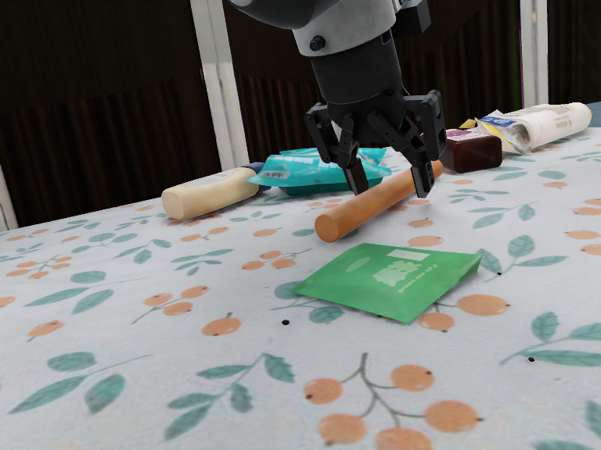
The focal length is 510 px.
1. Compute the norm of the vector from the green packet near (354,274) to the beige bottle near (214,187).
12.1 inches
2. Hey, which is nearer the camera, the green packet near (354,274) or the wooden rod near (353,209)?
The green packet
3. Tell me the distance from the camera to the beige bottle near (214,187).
24.0 inches
